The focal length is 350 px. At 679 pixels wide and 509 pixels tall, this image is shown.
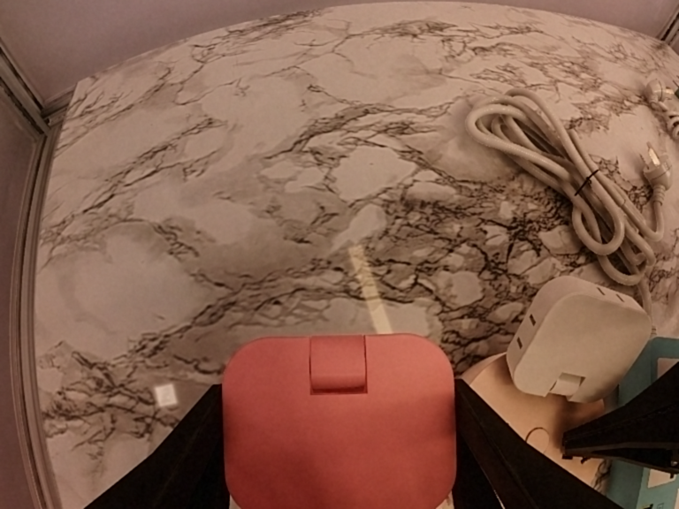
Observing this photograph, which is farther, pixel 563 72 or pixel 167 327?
pixel 563 72

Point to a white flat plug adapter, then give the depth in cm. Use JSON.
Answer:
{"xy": [572, 356], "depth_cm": 12.3}

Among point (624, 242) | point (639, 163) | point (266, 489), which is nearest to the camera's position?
point (266, 489)

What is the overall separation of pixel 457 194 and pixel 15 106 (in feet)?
1.567

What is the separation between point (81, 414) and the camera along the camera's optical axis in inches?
6.19

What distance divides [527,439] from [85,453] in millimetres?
252

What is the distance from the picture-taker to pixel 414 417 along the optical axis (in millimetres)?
85

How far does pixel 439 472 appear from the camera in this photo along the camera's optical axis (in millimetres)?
80

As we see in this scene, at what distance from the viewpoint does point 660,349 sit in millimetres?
147

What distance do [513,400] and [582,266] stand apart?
122mm

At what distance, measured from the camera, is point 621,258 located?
0.649 feet

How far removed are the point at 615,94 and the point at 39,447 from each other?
690mm

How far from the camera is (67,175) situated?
22.7 cm

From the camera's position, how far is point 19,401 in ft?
0.614

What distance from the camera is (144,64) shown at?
0.283 meters

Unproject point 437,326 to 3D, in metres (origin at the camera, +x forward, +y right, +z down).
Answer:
(0.186, 0.055, 0.041)

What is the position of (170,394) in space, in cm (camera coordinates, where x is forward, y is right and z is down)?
(16.7, -9.5, 7.9)

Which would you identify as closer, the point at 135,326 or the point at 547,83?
the point at 135,326
